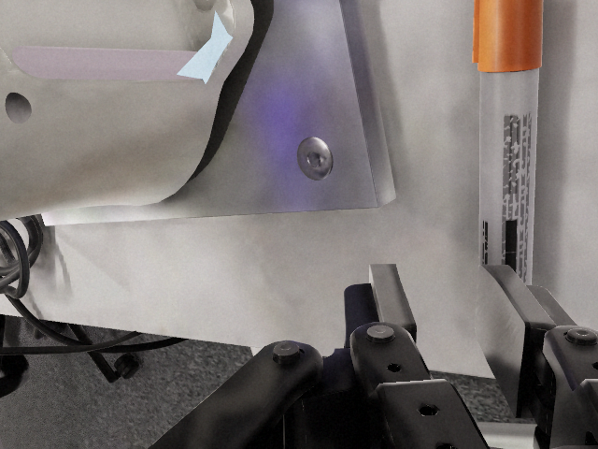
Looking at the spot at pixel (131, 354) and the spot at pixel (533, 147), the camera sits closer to the spot at pixel (533, 147).
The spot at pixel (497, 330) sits 15 cm from the camera.
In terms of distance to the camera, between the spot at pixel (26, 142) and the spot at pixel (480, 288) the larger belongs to the spot at pixel (26, 142).
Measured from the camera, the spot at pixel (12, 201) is 23 cm away.
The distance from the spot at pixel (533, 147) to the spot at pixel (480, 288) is 7 cm.
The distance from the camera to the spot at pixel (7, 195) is 22 cm.
